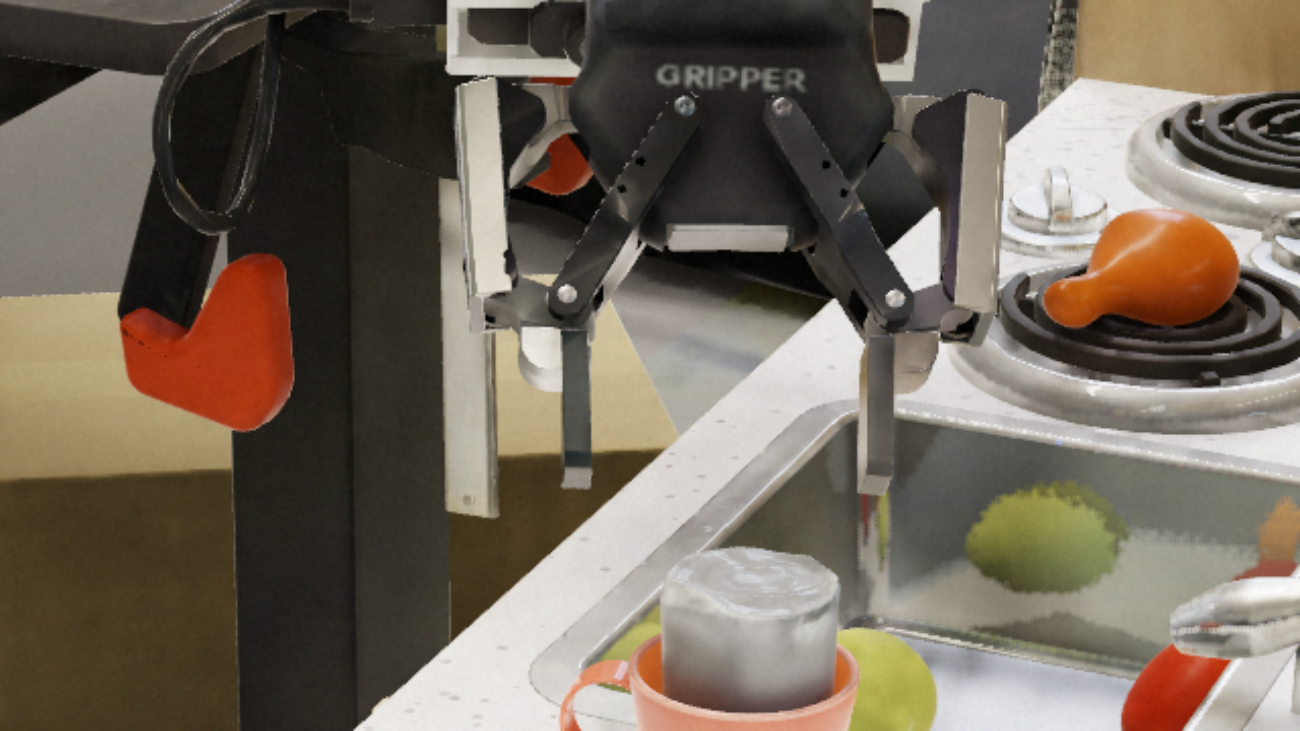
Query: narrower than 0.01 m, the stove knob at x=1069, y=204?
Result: No.
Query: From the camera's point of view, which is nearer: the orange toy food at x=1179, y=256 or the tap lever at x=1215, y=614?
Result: The tap lever.
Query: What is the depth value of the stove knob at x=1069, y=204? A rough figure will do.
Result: 1.5 m.
